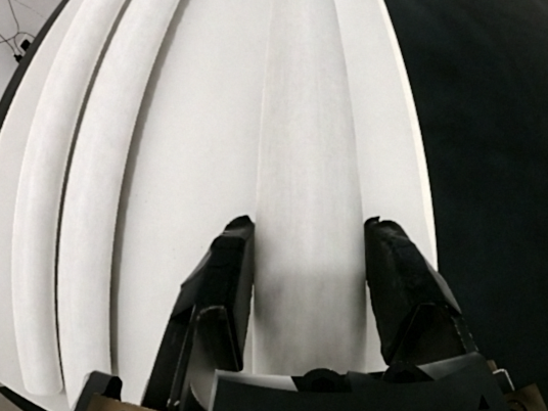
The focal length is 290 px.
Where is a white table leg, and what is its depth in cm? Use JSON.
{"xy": [332, 314], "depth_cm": 7.8}
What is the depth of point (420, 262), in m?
0.07
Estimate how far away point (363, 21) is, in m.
0.18
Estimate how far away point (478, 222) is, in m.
0.18
